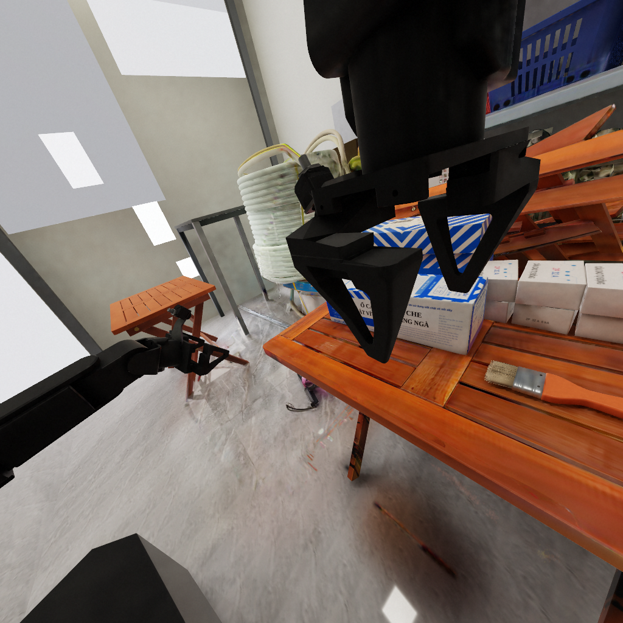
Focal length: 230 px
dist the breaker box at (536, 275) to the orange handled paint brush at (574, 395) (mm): 161
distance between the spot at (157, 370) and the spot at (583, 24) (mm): 1187
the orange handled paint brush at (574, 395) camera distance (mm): 217
